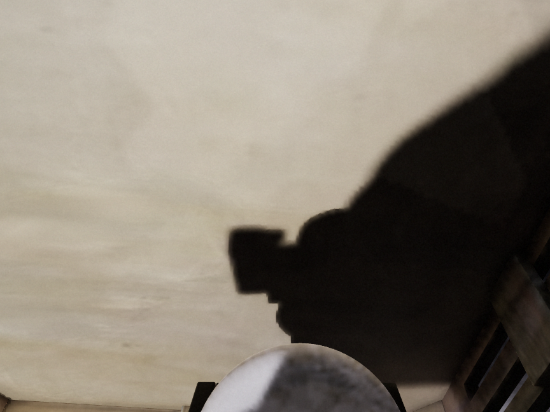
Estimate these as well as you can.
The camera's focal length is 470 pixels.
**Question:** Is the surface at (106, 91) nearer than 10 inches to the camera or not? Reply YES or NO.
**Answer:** YES.

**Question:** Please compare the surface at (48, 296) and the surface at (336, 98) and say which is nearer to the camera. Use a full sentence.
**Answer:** From the camera's viewpoint, the closer of the surface at (48, 296) and the surface at (336, 98) is the surface at (336, 98).

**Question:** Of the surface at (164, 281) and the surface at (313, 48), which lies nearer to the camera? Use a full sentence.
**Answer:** Checking the surface at (164, 281) against the surface at (313, 48), the one with less depth is the surface at (313, 48).

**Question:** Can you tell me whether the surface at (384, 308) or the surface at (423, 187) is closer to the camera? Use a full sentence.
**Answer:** Looking at the surface at (384, 308) and the surface at (423, 187), what sits nearer the lens is the surface at (423, 187).

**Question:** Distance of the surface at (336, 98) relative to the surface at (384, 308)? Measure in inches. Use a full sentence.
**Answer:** The estimated distance from the surface at (336, 98) to the surface at (384, 308) is 4.5 inches.

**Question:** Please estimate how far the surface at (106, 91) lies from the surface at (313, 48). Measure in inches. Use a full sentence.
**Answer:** The distance separating the surface at (106, 91) and the surface at (313, 48) is roughly 2.9 inches.

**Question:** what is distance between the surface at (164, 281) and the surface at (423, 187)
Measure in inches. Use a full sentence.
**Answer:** The segment joining the surface at (164, 281) and the surface at (423, 187) has a length of 4.9 inches.

